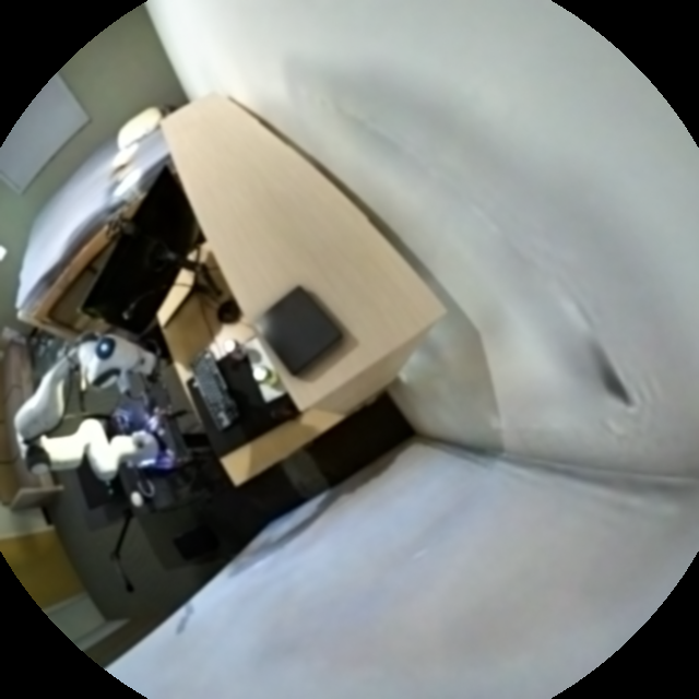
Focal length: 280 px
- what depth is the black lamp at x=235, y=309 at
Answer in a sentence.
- The distance from the camera to the black lamp at x=235, y=309 is 47.8 inches.
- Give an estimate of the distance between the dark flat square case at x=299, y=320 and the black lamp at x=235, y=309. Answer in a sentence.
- From the dark flat square case at x=299, y=320 to the black lamp at x=235, y=309 it is 38.3 inches.
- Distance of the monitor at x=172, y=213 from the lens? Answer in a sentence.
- From the viewpoint of this photo, the monitor at x=172, y=213 is 37.2 inches away.
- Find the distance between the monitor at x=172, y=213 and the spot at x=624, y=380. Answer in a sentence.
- The real-world distance between the monitor at x=172, y=213 and the spot at x=624, y=380 is approximately 57.0 inches.
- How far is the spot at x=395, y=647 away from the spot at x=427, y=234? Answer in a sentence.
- Going straight from the spot at x=395, y=647 to the spot at x=427, y=234 covers 23.1 inches.
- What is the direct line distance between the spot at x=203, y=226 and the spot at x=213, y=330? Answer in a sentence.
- The segment joining the spot at x=203, y=226 and the spot at x=213, y=330 has a length of 33.9 inches.
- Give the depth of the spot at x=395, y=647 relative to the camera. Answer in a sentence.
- The depth of the spot at x=395, y=647 is 8.1 inches.
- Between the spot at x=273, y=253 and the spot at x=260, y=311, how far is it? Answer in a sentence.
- Going straight from the spot at x=260, y=311 to the spot at x=273, y=253 covers 4.0 inches.
